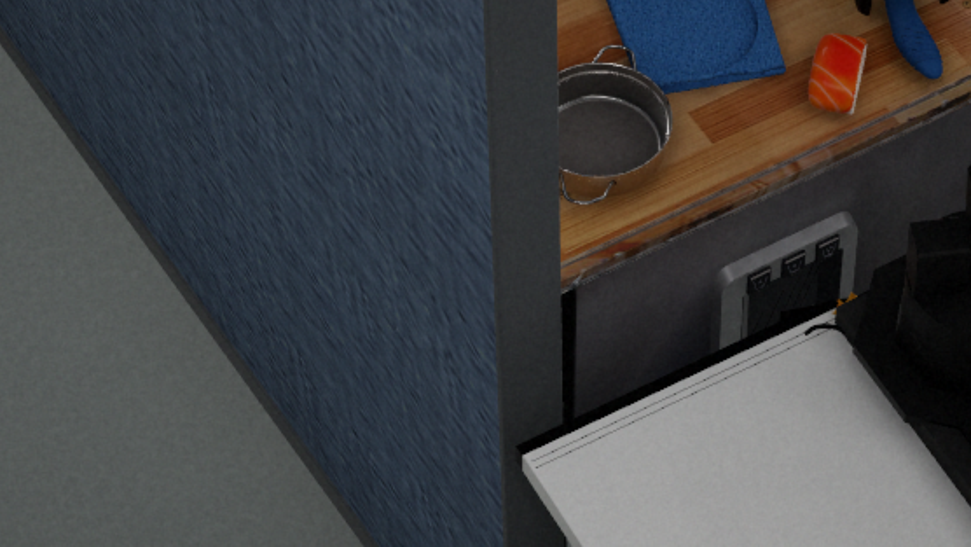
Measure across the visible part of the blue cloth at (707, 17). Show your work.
Physical span ≈ 10.7 cm
Edge pixels: (618, 34), (766, 7)
Apparent span = sqrt((766 - 618)^2 + (34 - 7)^2) = 150 px
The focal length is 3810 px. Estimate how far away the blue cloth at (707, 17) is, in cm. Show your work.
Distance from the camera = focal length * physical span / apparent span = 3810 * 10.7 / 150 = 271.8 cm
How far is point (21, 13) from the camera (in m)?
3.246
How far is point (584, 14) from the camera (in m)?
2.694
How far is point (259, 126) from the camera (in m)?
2.759
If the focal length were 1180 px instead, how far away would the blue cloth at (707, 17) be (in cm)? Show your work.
Distance from the camera = focal length * physical span / apparent span = 1180 * 10.7 / 150 = 84.2 cm
